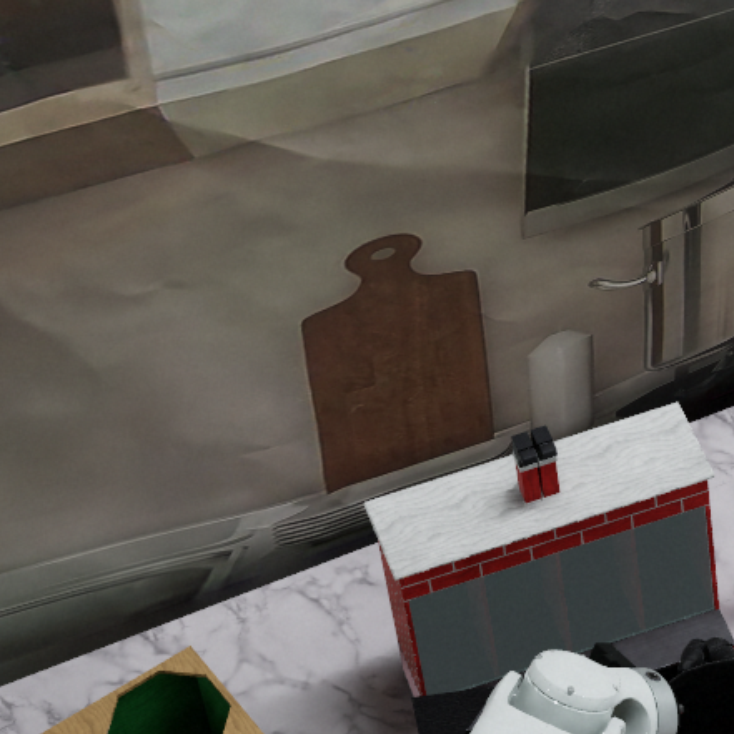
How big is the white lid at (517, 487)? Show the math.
Actual span ≈ 27.7 cm
Edges: (376, 533), (692, 431)
Apparent span = √((692 - 376)² + (533 - 431)²) = 332 px
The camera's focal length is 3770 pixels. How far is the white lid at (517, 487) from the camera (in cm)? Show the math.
Depth = focal length · actual span / apparent span = 3770 · 27.7 / 332 = 314.5 cm
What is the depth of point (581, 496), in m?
3.101
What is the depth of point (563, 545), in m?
3.113
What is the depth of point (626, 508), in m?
3.104
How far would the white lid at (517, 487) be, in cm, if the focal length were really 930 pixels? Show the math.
Depth = focal length · actual span / apparent span = 930 · 27.7 / 332 = 77.6 cm
